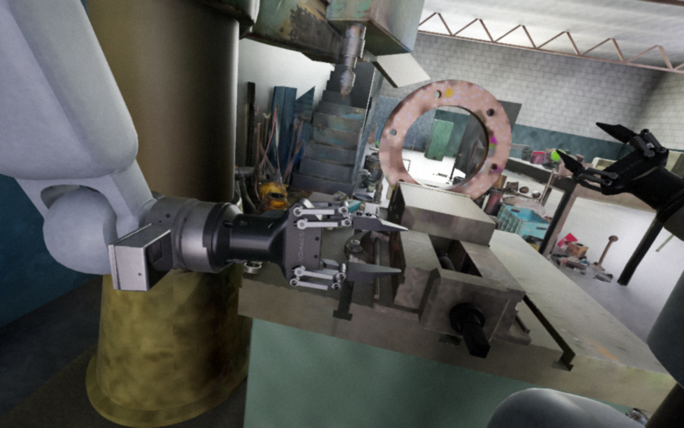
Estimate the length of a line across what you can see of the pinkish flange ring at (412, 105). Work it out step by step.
Real size ≈ 26.2 cm
Opposite edges: (382, 129), (510, 145)
Size in the image = sqrt((510 - 382)^2 + (145 - 129)^2) = 129 px
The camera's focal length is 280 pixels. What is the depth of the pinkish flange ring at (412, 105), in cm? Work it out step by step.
Distance from the camera = focal length * real size / size in the image = 280 * 26.2 / 129 = 56.9 cm
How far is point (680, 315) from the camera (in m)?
0.142
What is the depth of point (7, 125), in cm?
20.1
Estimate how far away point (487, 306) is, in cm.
32.6
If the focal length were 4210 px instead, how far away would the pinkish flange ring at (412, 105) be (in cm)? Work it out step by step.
Distance from the camera = focal length * real size / size in the image = 4210 * 26.2 / 129 = 855.1 cm
